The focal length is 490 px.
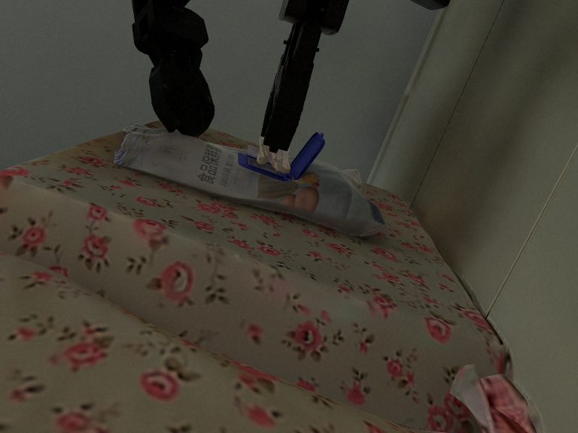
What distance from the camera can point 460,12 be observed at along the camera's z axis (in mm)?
998

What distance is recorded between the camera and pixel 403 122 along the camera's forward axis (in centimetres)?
117.6

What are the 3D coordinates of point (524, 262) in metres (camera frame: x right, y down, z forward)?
(0.206, 0.040, 0.430)

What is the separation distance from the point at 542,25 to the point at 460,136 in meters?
0.186

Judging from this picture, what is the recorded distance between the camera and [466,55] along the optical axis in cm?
84.7

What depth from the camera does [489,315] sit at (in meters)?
0.457

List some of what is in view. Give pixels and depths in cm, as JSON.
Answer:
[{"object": "cabinet door", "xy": [461, 28], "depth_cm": 94.5}]

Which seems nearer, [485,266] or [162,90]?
[485,266]

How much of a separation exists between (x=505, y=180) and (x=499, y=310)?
0.158 m

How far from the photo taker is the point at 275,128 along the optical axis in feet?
1.559

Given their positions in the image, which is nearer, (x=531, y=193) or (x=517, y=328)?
(x=517, y=328)

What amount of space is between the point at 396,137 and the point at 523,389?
0.884 m

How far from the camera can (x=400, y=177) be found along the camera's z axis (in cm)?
101.1

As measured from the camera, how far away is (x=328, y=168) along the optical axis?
62.1 centimetres

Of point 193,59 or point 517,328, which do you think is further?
point 193,59

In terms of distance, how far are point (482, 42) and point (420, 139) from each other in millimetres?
222

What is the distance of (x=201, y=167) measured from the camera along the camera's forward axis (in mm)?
537

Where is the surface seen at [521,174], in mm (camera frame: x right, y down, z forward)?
(236, -42, 498)
